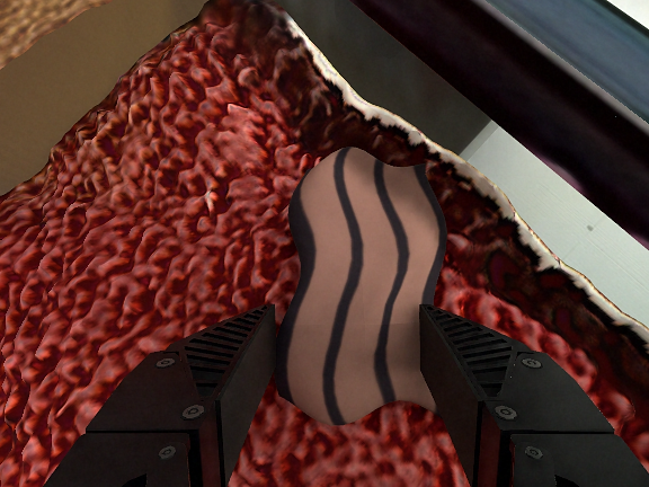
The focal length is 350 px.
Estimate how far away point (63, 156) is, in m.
0.207
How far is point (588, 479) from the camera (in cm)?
6.0
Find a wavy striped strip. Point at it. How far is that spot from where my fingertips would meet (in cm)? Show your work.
Where the fingertips would meet: pixel (347, 329), depth ~ 15.2 cm
Wavy striped strip: pixel (340, 338), depth ~ 13.8 cm
Ahead = object depth - fingertip depth = 13.8 - 15.2 = -1.4 cm
Right of the fingertips ~ -0.3 cm
Down from the fingertips ~ 0.0 cm
Distance = sqrt(ahead**2 + right**2 + down**2) = sqrt((-1.4)**2 + (-0.3)**2 + 0.0**2) = 1.4 cm
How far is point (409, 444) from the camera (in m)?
0.156
